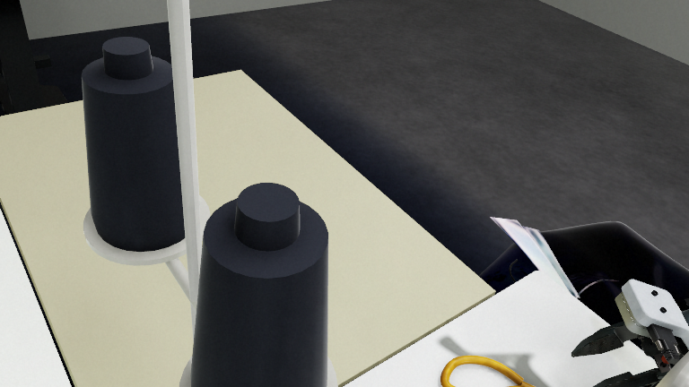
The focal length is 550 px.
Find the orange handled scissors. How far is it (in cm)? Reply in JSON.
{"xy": [446, 377], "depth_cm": 59.5}
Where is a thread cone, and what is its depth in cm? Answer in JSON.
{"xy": [243, 251], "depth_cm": 19.2}
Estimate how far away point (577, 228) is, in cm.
117.7
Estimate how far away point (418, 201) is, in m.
2.069
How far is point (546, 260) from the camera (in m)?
0.948
